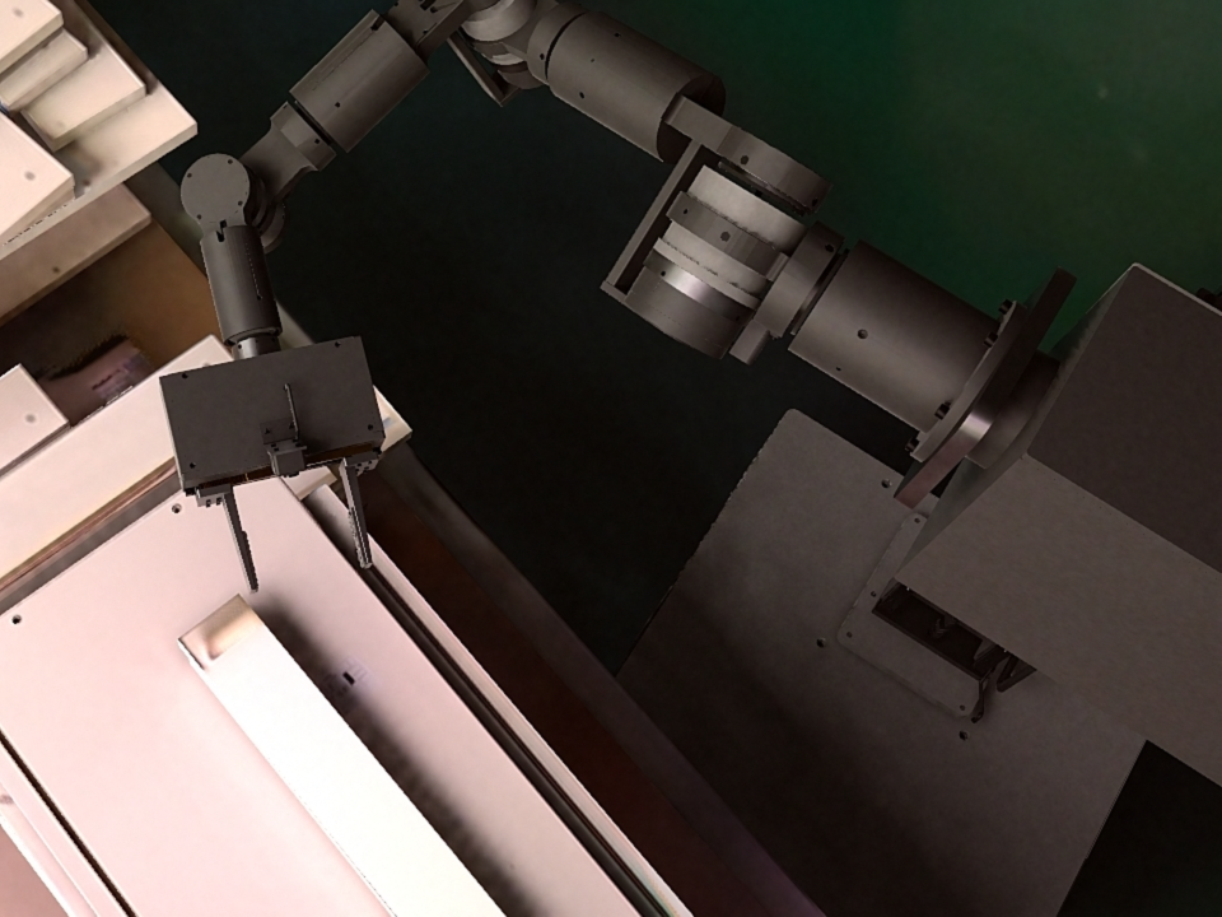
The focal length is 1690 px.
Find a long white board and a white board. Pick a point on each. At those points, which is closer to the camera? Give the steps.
Long white board: at (325, 763), depth ≈ 131.0 cm
White board: at (19, 536), depth ≈ 149.4 cm
Depths: 131.0 < 149.4
Closer to the camera: long white board
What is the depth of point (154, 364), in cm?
172.6
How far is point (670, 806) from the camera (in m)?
1.590
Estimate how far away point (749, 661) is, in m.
1.928
